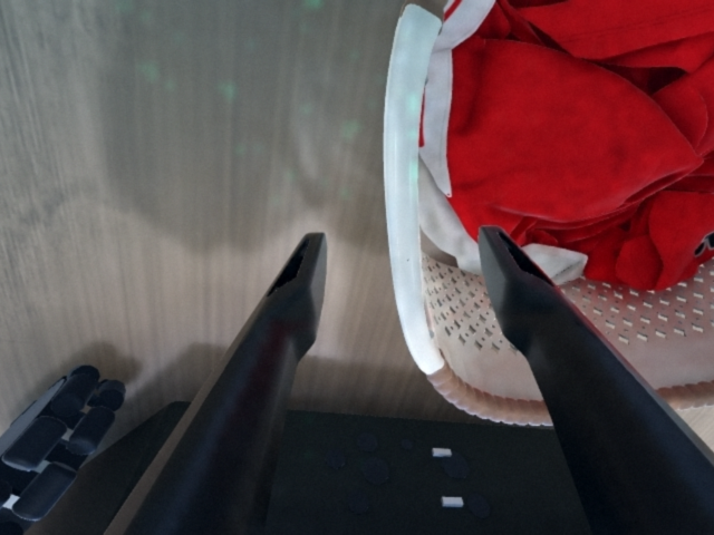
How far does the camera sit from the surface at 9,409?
35.5 cm
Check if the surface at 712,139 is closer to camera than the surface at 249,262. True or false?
True
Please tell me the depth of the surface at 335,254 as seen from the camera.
28.6 cm
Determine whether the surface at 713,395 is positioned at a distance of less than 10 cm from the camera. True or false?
False
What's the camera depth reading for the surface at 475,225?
21.0 cm
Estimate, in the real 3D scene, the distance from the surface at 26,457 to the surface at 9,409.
16.3 cm
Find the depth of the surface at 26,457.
23.9 cm
